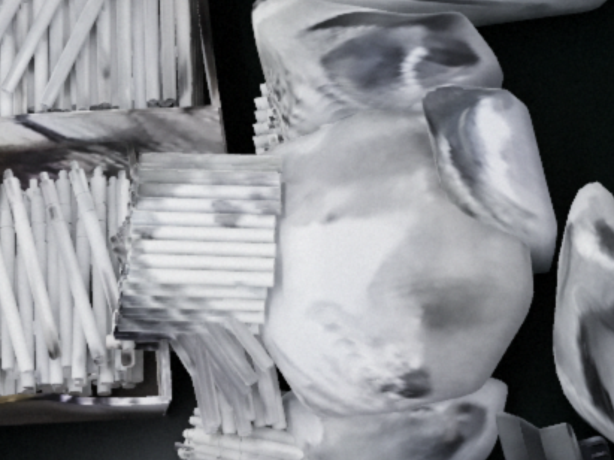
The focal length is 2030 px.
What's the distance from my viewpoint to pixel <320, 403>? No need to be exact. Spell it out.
five feet
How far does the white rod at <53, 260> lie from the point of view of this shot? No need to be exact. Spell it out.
five feet
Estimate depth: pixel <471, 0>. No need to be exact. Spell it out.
five feet
